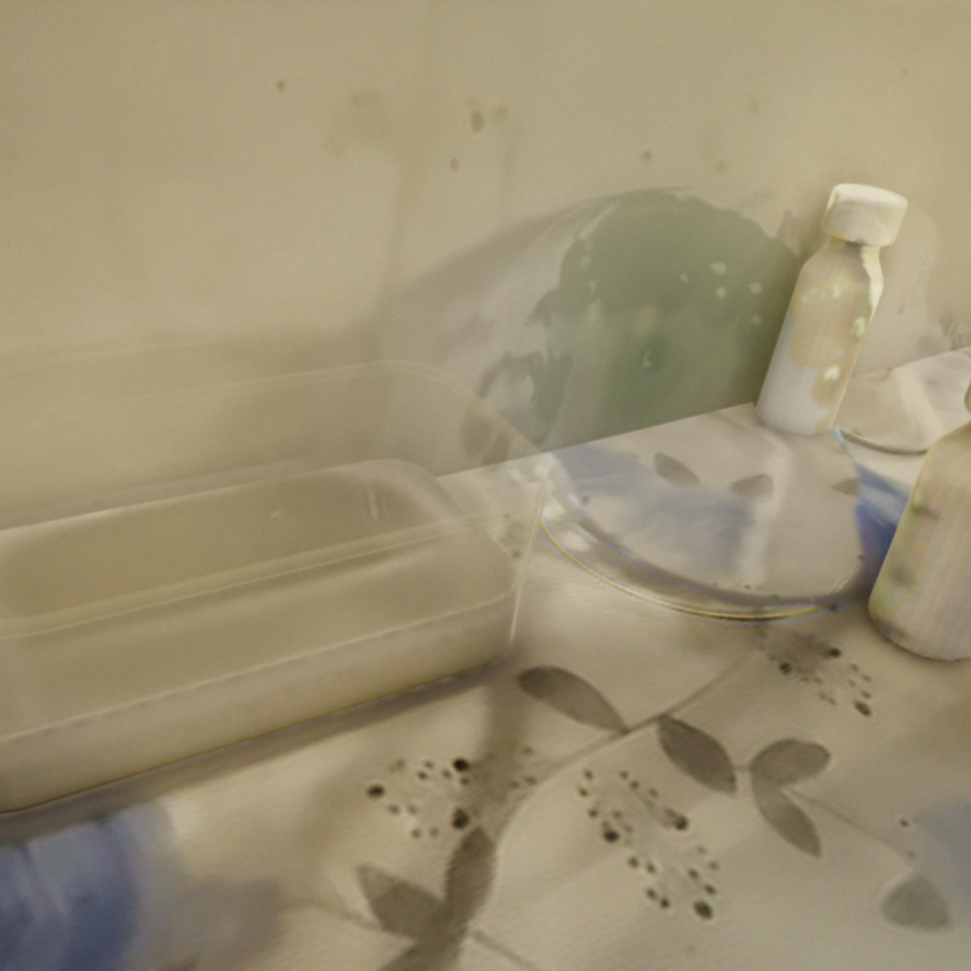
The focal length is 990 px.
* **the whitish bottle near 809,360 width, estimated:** 1.4 inches
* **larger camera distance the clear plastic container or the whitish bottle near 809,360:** the whitish bottle
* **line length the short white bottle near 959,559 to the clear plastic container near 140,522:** 10.0 inches
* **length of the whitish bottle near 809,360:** 3.4 inches
